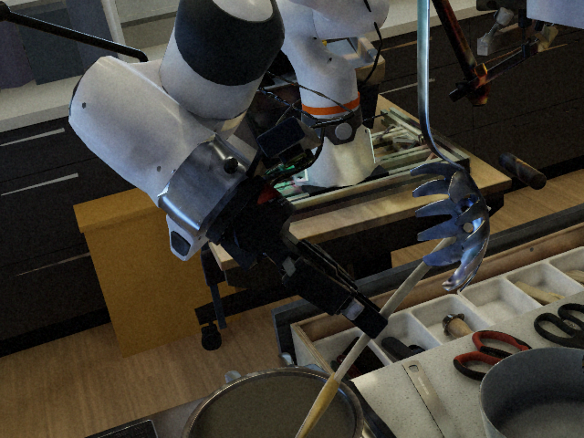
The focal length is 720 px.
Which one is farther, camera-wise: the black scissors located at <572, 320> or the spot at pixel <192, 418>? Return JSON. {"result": "black scissors located at <572, 320>"}
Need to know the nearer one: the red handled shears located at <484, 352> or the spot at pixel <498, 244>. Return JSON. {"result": "red handled shears located at <484, 352>"}
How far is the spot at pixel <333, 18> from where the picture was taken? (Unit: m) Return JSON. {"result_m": 1.254}
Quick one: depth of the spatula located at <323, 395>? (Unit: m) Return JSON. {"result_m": 0.644}
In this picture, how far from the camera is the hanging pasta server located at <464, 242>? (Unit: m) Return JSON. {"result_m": 0.446}
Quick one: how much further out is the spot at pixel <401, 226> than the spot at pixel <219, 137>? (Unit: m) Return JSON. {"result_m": 0.750}
